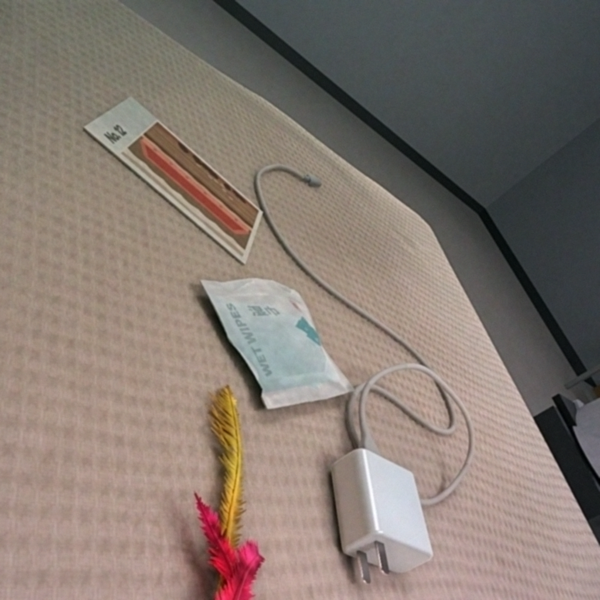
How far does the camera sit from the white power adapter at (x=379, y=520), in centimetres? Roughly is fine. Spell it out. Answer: Thirty-two centimetres
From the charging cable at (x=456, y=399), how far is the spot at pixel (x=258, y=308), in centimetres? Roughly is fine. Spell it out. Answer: Seventeen centimetres
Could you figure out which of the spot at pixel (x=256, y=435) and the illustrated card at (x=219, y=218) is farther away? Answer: The illustrated card at (x=219, y=218)
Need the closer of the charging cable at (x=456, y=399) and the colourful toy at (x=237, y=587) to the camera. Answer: The colourful toy
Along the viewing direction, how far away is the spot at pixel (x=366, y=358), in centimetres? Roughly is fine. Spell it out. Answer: Forty-eight centimetres
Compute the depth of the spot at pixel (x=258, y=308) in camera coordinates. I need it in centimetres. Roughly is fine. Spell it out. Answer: Thirty-nine centimetres
